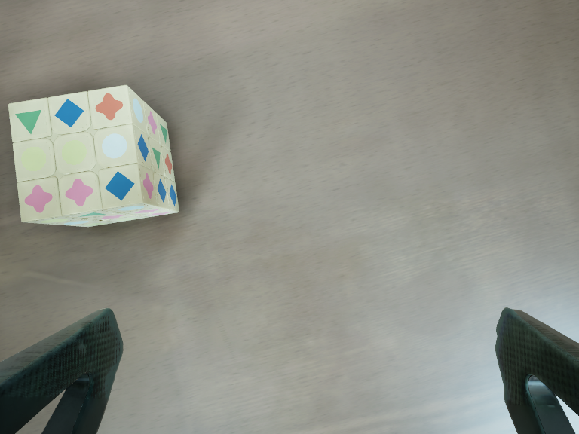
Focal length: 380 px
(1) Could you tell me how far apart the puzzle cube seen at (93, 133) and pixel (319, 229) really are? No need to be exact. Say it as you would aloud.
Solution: Five inches
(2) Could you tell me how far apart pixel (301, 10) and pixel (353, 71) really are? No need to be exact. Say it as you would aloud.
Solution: Two inches
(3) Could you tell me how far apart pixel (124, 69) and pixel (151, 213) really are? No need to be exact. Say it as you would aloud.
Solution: Four inches
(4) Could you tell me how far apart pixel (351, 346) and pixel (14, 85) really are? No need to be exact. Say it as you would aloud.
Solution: Ten inches
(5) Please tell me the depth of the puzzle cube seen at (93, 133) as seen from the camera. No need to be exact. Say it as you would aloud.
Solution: Seven inches
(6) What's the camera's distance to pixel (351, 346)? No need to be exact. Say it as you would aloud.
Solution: Nine inches
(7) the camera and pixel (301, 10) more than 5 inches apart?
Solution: Yep
